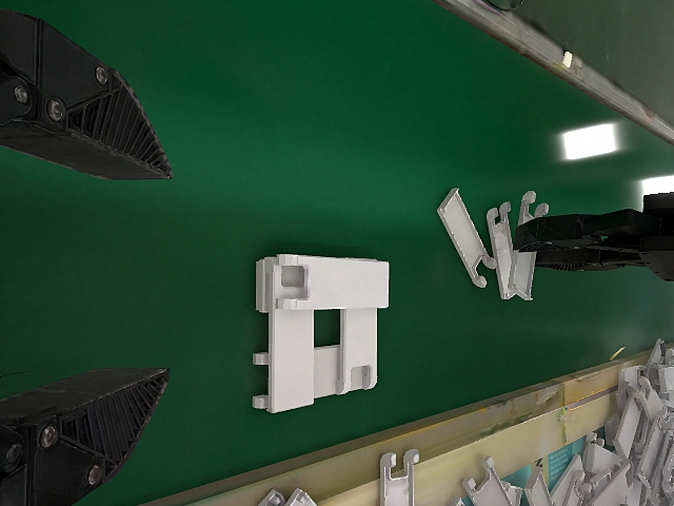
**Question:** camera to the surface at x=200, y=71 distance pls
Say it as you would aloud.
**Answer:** three hundred fifty millimetres

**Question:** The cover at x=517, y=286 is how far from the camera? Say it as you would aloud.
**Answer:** five hundred eighteen millimetres

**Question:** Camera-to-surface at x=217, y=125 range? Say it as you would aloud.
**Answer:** three hundred fifty-eight millimetres

